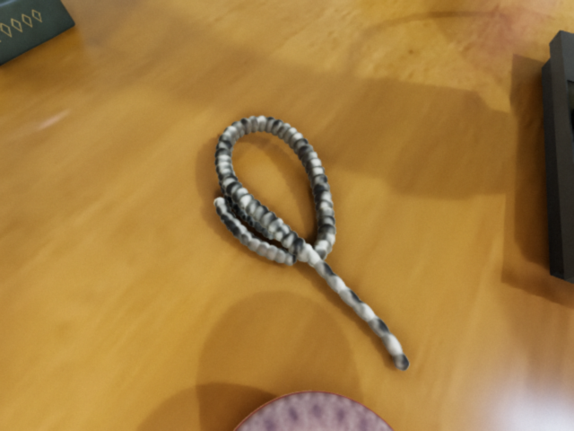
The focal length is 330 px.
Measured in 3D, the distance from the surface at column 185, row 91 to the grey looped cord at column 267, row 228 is 122 mm.
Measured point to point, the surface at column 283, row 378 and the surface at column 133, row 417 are 58 mm apart.
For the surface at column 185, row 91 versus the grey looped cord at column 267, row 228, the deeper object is the surface at column 185, row 91.
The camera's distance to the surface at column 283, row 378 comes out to 133 mm.
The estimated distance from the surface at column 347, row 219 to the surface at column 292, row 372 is 80 mm.
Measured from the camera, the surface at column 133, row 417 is 122 mm away.
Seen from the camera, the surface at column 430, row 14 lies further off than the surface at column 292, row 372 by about 153 mm.
